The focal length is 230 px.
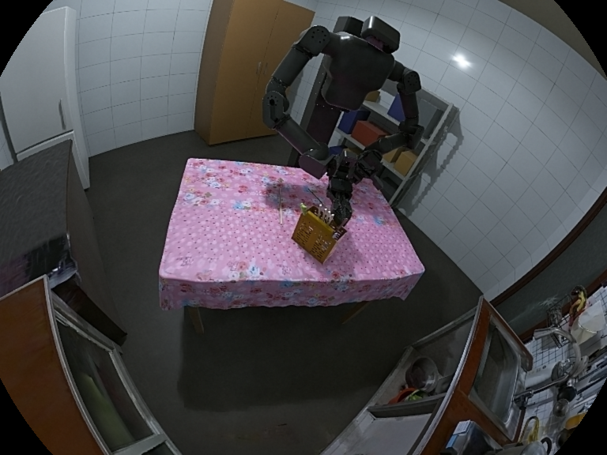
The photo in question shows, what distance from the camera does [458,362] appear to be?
1.125 metres

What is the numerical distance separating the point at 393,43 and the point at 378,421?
1772mm

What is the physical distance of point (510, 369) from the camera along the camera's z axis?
0.748 meters

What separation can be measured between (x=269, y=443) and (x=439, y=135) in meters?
2.801

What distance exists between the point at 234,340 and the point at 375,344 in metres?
0.932

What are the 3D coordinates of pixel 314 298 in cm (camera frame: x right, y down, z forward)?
(4.0, 26.3, 84.1)

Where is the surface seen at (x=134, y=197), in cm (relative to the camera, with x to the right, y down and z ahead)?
(-143.9, -25.3, 161.9)

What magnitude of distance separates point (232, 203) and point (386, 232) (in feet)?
2.308

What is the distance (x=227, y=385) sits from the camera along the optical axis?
100.5cm

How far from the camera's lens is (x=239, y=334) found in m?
1.230

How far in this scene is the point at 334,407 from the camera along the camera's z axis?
1.064 meters

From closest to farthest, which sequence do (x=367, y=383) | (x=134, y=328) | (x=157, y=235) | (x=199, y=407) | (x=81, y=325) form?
(x=81, y=325) < (x=199, y=407) < (x=134, y=328) < (x=367, y=383) < (x=157, y=235)

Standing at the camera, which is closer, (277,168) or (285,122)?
(285,122)

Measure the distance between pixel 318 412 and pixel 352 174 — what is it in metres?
1.284

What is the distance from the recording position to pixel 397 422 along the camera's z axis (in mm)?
793

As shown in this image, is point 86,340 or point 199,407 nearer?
point 86,340

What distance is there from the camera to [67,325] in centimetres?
46.4

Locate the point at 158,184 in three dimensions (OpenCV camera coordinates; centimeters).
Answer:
(-131.0, -38.9, 180.4)

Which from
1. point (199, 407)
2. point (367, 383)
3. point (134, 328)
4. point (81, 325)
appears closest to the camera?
point (81, 325)

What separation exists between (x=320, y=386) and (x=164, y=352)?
0.906 meters

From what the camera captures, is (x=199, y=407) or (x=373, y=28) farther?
(x=199, y=407)

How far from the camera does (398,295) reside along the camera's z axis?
1.029 m

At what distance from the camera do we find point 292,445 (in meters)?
0.854
